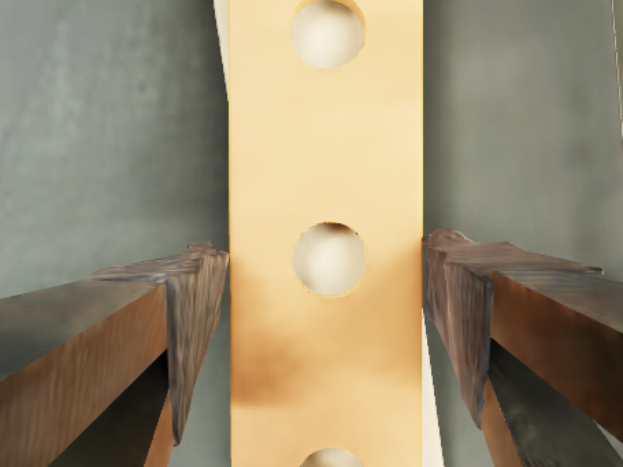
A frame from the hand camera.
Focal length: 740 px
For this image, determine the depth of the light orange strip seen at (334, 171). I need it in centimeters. 11.8 cm
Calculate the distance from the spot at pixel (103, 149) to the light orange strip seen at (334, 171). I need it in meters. 0.046 m
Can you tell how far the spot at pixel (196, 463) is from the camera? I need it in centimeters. 13.9 cm
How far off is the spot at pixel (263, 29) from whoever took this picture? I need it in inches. 4.6 in
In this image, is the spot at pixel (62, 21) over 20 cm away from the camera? No
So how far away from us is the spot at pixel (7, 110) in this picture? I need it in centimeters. 13.6 cm
